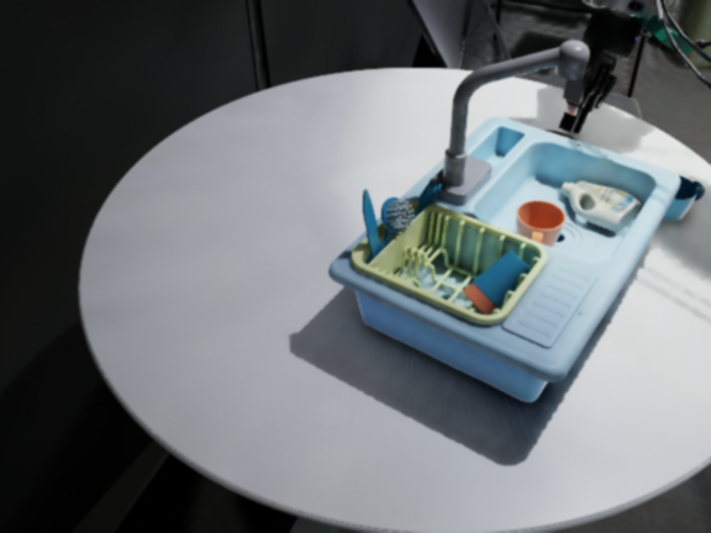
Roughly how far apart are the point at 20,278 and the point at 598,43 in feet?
3.62

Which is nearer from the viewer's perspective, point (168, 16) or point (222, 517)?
point (168, 16)

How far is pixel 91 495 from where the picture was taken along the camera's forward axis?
180.0 cm

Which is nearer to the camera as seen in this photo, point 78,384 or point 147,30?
point 147,30

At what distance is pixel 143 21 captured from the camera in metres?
1.46

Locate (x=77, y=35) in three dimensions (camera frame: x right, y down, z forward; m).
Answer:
(-0.506, -0.421, 1.326)

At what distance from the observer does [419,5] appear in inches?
52.87

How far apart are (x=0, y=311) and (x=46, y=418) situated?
0.32m

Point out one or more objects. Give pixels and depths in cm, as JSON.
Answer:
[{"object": "light blue toy sink", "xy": [558, 336], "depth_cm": 68.2}, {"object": "yellow green dish rack", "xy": [405, 246], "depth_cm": 81.4}, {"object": "white bottle", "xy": [615, 215], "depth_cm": 87.5}, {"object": "blue flat utensil", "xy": [373, 246], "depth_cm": 77.6}]

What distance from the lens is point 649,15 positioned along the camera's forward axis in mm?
1015

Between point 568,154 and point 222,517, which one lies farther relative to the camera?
point 222,517

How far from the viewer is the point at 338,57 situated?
2.34m

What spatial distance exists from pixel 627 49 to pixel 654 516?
49.73 inches

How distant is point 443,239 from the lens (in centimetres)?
83.3

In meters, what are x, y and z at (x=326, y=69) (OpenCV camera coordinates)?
(-0.090, -0.620, 2.269)

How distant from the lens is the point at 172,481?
1.90 m

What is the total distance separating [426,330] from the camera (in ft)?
2.47

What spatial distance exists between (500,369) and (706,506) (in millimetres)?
1414
